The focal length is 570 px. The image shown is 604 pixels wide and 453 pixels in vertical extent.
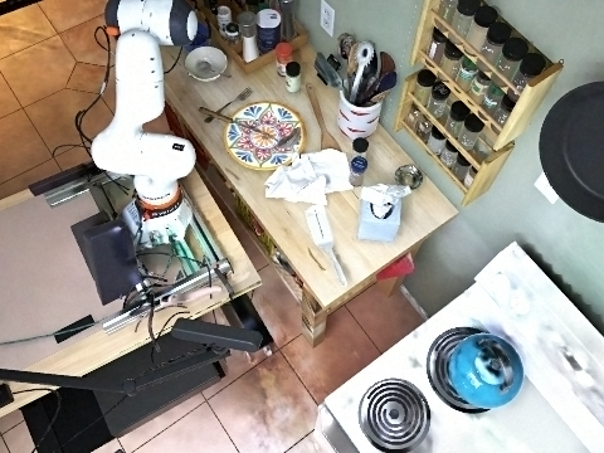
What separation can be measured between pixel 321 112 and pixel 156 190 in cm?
67.4

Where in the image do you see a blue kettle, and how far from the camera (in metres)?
(464, 365), 1.481 metres

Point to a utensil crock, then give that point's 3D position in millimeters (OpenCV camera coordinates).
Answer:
[352, 116], at (160, -344, 1782)

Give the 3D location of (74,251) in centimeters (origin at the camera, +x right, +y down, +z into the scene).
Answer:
(-68.5, 7.4, 177.9)

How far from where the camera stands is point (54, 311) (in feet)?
5.559

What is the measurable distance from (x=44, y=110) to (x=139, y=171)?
6.251 feet

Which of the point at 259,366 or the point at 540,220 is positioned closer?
the point at 540,220

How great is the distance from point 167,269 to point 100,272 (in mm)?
262

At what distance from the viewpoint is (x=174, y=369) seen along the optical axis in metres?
1.166

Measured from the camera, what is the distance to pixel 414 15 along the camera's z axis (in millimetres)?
1464

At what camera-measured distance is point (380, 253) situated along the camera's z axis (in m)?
1.728

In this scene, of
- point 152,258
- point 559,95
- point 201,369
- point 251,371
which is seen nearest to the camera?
point 559,95

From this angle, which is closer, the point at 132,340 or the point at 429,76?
the point at 429,76

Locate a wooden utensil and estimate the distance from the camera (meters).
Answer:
(329, 144), 1.883 meters

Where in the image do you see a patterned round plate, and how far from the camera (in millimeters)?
(240, 139), 1887 millimeters

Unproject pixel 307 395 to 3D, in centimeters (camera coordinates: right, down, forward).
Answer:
(2.5, 72.3, 244.9)

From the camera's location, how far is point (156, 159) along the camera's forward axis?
143.2 centimetres

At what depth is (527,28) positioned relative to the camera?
1.159m

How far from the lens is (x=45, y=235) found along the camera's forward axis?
180.0 cm

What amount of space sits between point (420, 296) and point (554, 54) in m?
1.509

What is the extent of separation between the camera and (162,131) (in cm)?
301.1
